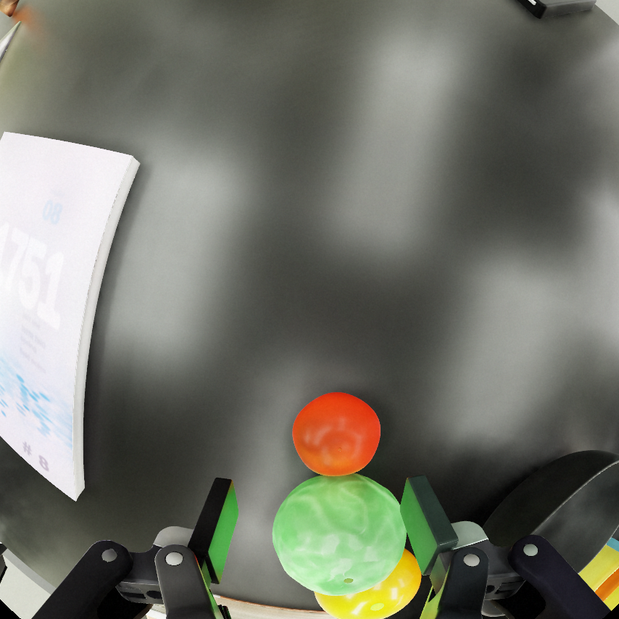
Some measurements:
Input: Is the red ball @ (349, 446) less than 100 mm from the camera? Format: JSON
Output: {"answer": false}
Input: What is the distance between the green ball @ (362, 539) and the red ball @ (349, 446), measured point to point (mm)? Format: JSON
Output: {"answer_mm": 49}
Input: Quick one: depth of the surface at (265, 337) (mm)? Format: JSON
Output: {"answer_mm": 174}
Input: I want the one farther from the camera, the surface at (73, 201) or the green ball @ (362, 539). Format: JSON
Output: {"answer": "surface at (73, 201)"}
